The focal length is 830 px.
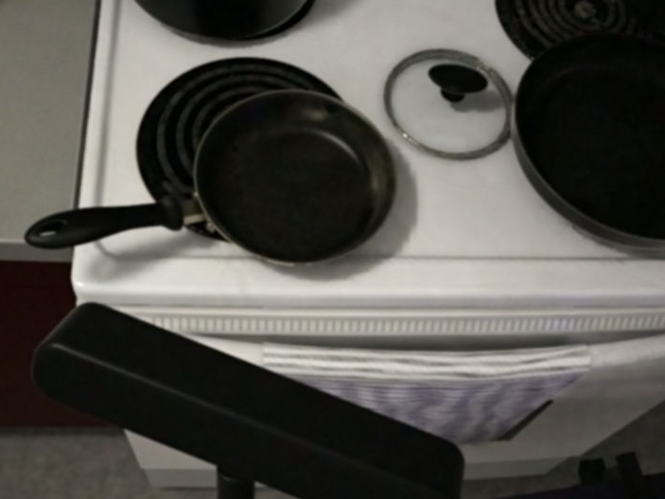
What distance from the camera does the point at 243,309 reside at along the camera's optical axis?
0.81 metres

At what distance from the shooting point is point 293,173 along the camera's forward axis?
0.84 meters

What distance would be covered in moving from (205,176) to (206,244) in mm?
67

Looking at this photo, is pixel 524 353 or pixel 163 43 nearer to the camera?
pixel 524 353

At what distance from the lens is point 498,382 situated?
0.85 m

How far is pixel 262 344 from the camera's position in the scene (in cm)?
86.0

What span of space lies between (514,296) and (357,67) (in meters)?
0.32

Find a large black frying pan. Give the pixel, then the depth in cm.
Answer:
[604,148], 89.8 cm

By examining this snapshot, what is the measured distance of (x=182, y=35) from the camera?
93.3 cm

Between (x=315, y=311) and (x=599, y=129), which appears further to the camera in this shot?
(x=599, y=129)

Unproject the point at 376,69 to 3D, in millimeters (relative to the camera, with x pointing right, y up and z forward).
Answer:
(51, 204, 939)

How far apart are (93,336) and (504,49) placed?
76.3 centimetres

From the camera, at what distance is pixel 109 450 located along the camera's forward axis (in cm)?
159.6

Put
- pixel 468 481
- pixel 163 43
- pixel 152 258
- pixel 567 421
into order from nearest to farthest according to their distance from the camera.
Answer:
pixel 152 258
pixel 163 43
pixel 567 421
pixel 468 481

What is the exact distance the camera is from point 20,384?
1289 millimetres

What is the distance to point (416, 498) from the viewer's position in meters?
0.31

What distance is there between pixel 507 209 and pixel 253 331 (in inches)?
11.54

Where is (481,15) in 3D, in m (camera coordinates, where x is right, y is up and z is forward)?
(0.180, 0.282, 0.995)

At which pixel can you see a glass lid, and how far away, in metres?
(447,106), 0.894 metres
